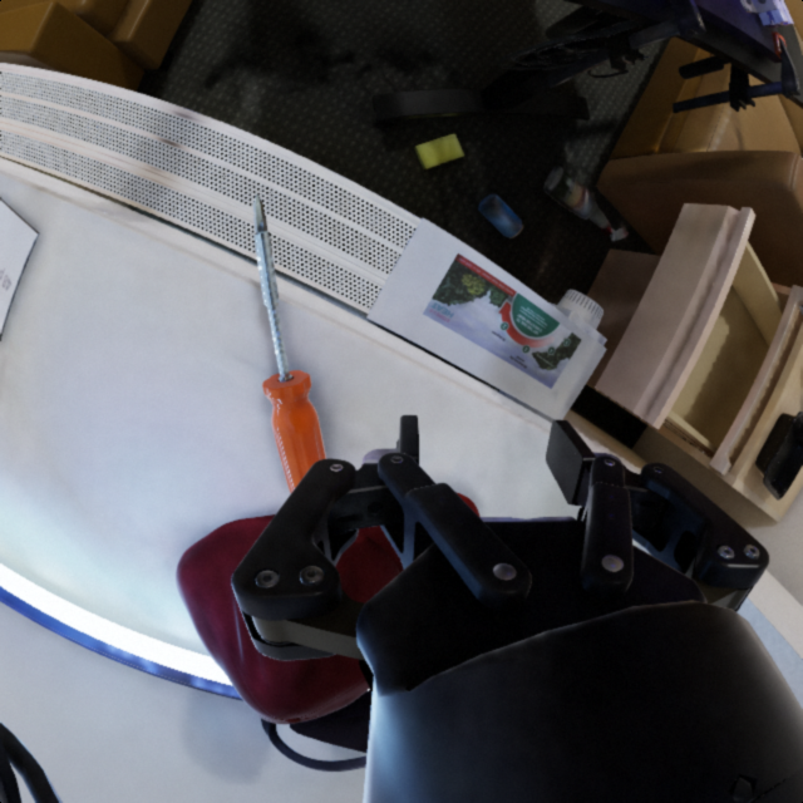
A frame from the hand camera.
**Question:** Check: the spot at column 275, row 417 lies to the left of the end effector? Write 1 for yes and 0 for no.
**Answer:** 1

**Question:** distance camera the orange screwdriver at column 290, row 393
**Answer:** approx. 8.4 inches

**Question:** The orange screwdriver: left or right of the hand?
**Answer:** left

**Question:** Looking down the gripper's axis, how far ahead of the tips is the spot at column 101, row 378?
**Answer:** approx. 1.5 inches

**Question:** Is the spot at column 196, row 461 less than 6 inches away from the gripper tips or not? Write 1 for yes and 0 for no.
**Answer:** 0

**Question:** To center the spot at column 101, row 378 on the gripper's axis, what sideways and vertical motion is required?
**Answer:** left 9.5 inches, then up 0.5 inches

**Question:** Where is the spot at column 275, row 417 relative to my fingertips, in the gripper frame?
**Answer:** left 4.5 inches, then down 0.6 inches, then forward 1.8 inches

